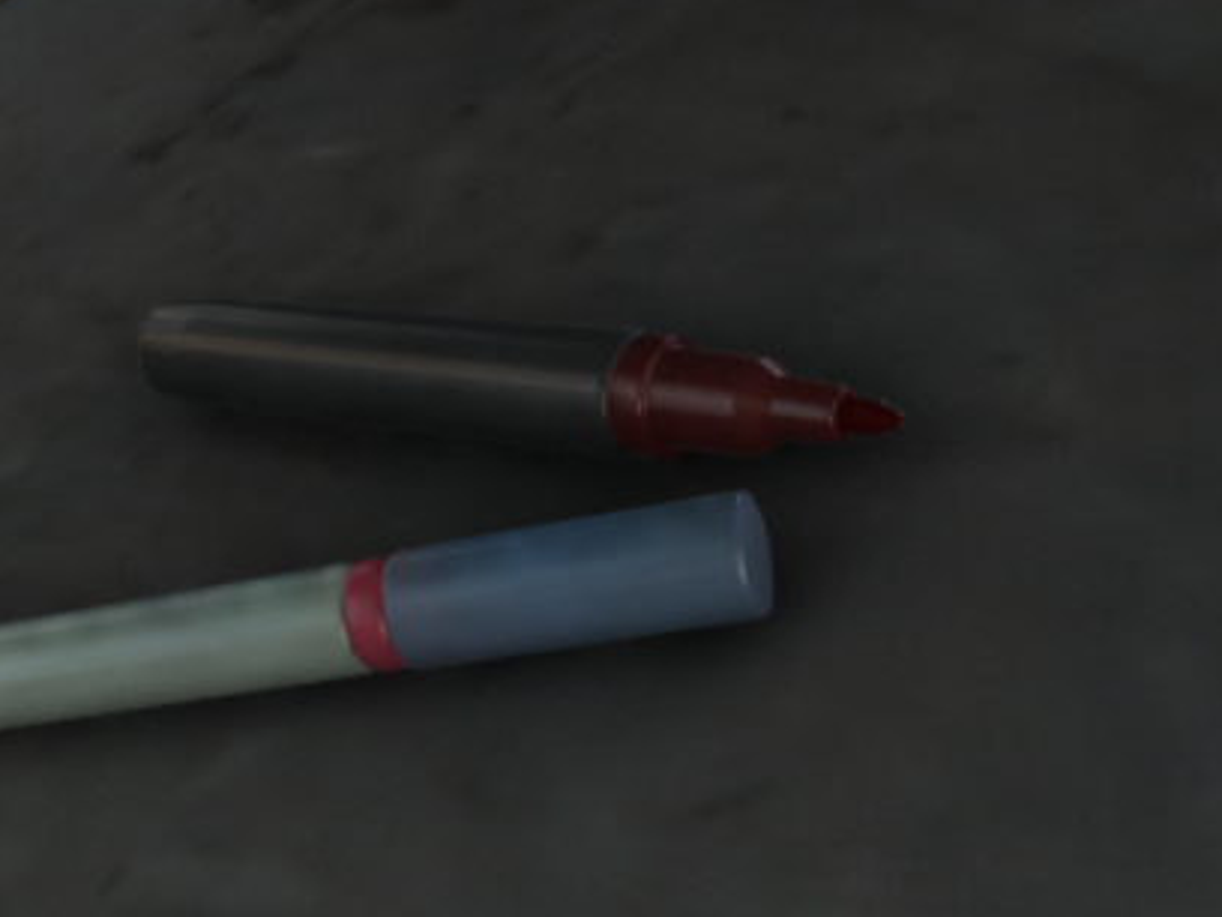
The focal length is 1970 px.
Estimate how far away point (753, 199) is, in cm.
28.2
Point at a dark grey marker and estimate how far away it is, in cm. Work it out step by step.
Location: (660, 409)
Edge pixels: (515, 443), (523, 321)
Span in the image = sqrt((523 - 515)^2 + (443 - 321)^2) = 122 px
Real span ≈ 1.5 cm
Distance from the camera = focal length * real span / span in the image = 1970 * 1.5 / 122 = 24.2 cm
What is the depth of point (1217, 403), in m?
0.212
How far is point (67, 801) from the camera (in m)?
0.237
